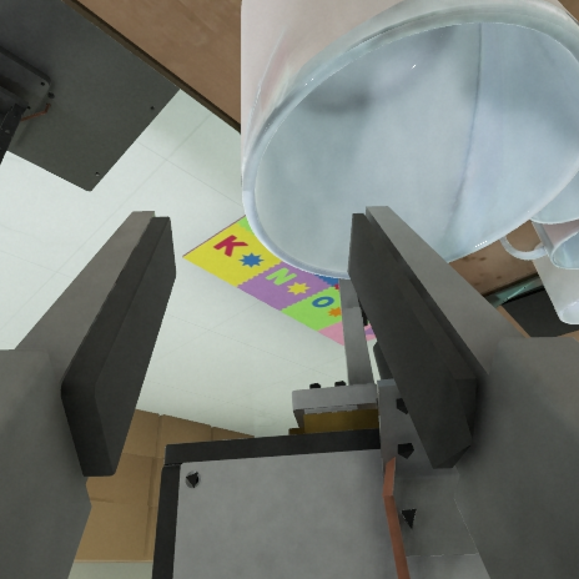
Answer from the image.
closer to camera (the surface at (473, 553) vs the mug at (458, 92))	the surface at (473, 553)
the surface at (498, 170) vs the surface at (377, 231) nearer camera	the surface at (377, 231)
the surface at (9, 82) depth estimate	666 mm
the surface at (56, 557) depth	38 mm
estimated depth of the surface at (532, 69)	121 mm
